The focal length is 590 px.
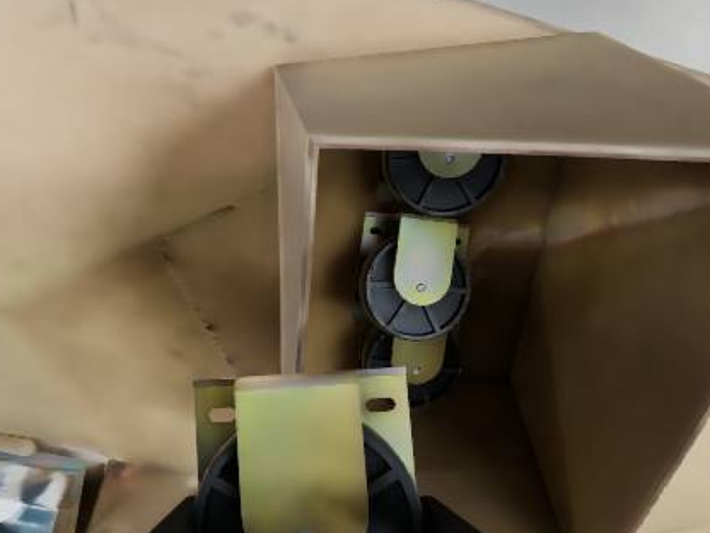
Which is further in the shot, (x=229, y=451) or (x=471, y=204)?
(x=471, y=204)

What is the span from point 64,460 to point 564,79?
342 mm

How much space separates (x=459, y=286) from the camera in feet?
0.924

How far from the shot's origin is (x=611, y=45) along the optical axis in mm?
237

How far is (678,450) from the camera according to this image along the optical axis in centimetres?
20.4

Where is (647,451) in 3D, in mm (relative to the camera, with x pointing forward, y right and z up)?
(219, 100, -65)

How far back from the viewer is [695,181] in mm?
199

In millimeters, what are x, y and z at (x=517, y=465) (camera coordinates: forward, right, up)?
(305, 79, -99)

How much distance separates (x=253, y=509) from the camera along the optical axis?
11.8 cm

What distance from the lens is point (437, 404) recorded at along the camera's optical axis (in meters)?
0.330

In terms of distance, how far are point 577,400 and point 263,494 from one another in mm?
189

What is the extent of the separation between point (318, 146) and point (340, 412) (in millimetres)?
57

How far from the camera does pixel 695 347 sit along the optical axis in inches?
7.79

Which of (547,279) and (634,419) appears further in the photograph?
(547,279)

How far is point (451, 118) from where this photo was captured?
0.501ft

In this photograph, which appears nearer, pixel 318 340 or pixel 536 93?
pixel 536 93

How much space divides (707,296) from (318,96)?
0.132 meters
